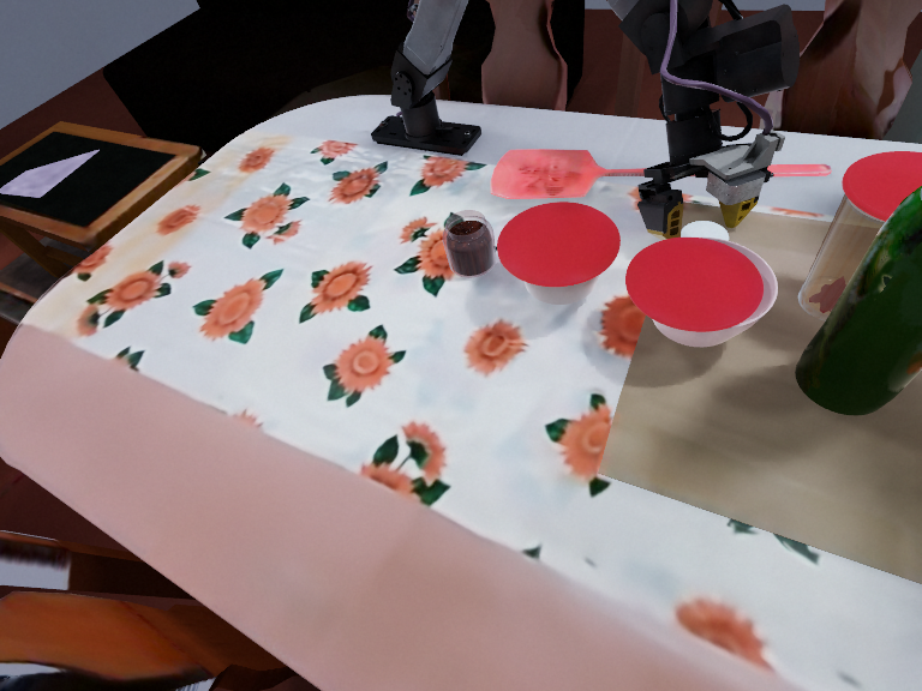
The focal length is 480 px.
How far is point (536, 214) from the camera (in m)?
0.58
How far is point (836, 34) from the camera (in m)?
0.63
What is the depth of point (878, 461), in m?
0.43
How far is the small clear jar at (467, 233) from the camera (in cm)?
62.3
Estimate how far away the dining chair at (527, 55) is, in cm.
86.1
